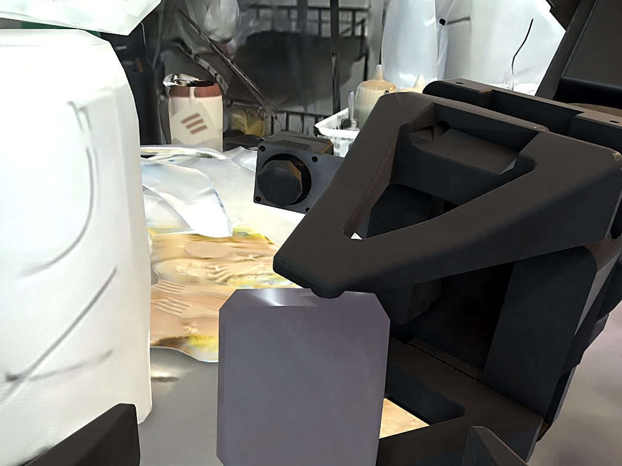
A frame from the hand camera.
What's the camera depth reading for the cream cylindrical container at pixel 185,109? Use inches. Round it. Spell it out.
Thirty-two inches
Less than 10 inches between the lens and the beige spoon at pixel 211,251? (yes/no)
No
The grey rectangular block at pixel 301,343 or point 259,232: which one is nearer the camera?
The grey rectangular block at pixel 301,343
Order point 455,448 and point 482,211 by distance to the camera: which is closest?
Point 482,211
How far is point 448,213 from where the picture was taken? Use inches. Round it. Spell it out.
Five inches
